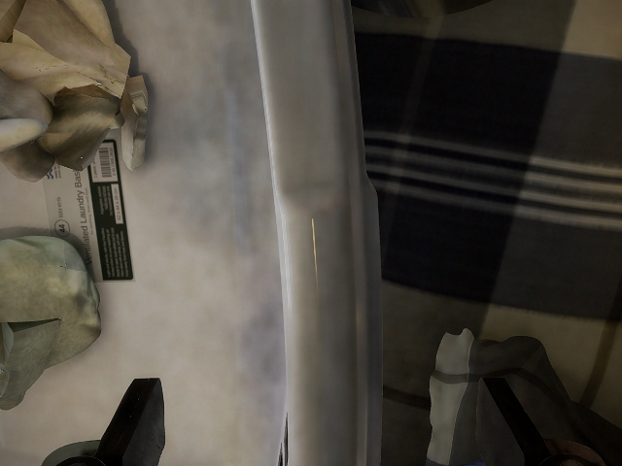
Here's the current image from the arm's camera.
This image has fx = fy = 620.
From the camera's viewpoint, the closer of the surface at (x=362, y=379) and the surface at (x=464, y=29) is the surface at (x=362, y=379).
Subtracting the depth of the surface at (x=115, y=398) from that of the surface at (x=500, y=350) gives -13.5 centimetres.
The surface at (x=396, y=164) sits 40.0 centimetres from the camera.
